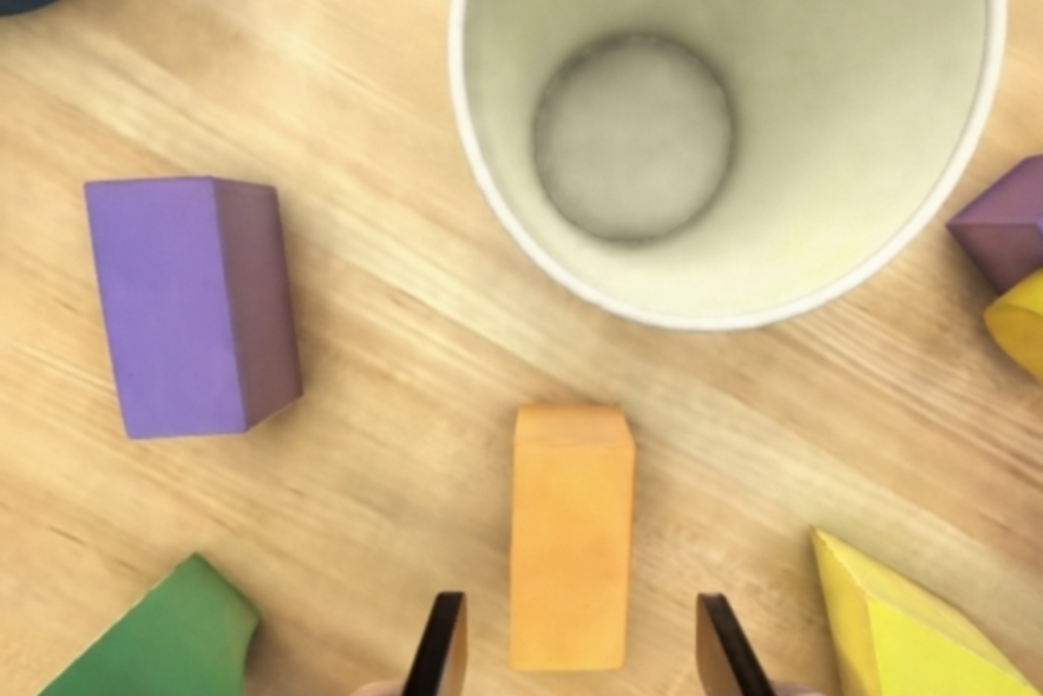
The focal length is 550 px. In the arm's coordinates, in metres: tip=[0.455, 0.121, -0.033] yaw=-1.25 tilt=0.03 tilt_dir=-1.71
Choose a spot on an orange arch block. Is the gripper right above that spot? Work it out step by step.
Orange arch block: at (580, 537)
Spot straight below the gripper: (573, 554)
Gap right in the image ≈ 0.002 m
Gap up in the image ≈ 0.006 m
Image right, in the arm's axes = (cos(yaw), sin(yaw)) = (cos(-1.25), sin(-1.25)) = (0.315, -0.949)
Image up, in the arm's axes = (-sin(yaw), cos(yaw)) = (0.949, 0.315)
Move = gap right · image right + gap up · image up = 0.002 · (0.315, -0.949) + 0.006 · (0.949, 0.315) = (0.006, 0.000) m
Goal = tip + move = (0.455, 0.121) + (0.006, 0.000) = (0.461, 0.121) m
Length of the move = √(0.006² + 0.000²) = 0.006 m
Lined up (within 0.02 m)? 0.006 < 0.02, so yes
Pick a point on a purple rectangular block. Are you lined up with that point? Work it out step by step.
Purple rectangular block: at (165, 235)
Spot straight below the gripper: (573, 554)
Gap right in the image ≈ -0.117 m
Gap up in the image ≈ 0.099 m
Image right, in the arm's axes = (cos(yaw), sin(yaw)) = (cos(-1.25), sin(-1.25)) = (0.315, -0.949)
Image up, in the arm's axes = (-sin(yaw), cos(yaw)) = (0.949, 0.315)
Move = gap right · image right + gap up · image up = -0.117 · (0.315, -0.949) + 0.099 · (0.949, 0.315) = (0.057, 0.142) m
Goal = tip + move = (0.455, 0.121) + (0.057, 0.142) = (0.512, 0.263) m
Length of the move = √(0.057² + 0.142²) = 0.153 m
Lined up (within 0.02 m)? 0.153 ≥ 0.02, so no
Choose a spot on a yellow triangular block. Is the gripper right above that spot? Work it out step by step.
Yellow triangular block: at (872, 615)
Spot straight below the gripper: (573, 554)
Gap right in the image ≈ 0.096 m
Gap up in the image ≈ -0.023 m
Image right, in the arm's axes = (cos(yaw), sin(yaw)) = (cos(-1.25), sin(-1.25)) = (0.315, -0.949)
Image up, in the arm's axes = (-sin(yaw), cos(yaw)) = (0.949, 0.315)
Move = gap right · image right + gap up · image up = 0.096 · (0.315, -0.949) + (-0.023) · (0.949, 0.315) = (0.008, -0.098) m
Goal = tip + move = (0.455, 0.121) + (0.008, -0.098) = (0.463, 0.023) m
Length of the move = √(0.008² + (-0.098)²) = 0.098 m
Lined up (within 0.02 m)? 0.098 ≥ 0.02, so no
